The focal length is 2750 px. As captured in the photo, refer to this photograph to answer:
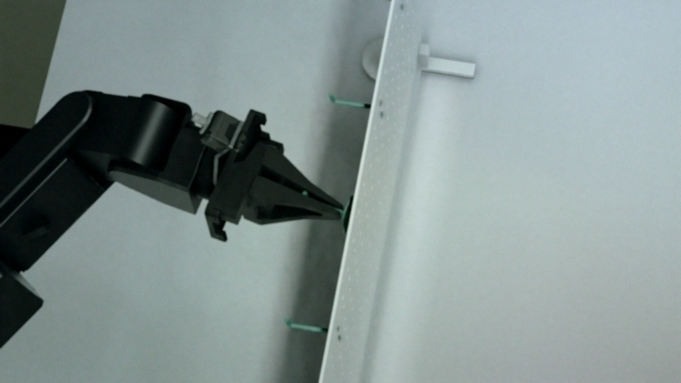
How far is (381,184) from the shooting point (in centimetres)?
248.3

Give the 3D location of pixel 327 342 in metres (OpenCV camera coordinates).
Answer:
(-0.010, 0.122, 2.220)

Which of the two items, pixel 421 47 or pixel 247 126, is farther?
pixel 421 47

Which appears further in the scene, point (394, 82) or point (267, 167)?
point (394, 82)

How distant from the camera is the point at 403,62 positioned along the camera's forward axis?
252.2 cm

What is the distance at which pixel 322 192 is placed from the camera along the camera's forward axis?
7.563 feet

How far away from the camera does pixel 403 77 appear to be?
2542 millimetres

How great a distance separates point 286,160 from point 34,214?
0.227 meters

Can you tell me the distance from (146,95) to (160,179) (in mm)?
85

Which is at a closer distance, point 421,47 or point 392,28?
point 392,28

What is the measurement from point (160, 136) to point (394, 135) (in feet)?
0.987

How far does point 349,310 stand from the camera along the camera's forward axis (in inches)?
92.80

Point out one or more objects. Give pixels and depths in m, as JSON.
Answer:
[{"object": "white perforated mounting plate", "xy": [372, 204], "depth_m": 2.425}]

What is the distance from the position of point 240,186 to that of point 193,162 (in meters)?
0.046

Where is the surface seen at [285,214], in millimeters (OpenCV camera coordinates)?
(-47, 19, 2331)

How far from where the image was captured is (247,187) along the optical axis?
229.0cm

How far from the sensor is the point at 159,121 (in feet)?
7.630

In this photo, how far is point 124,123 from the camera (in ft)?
7.643
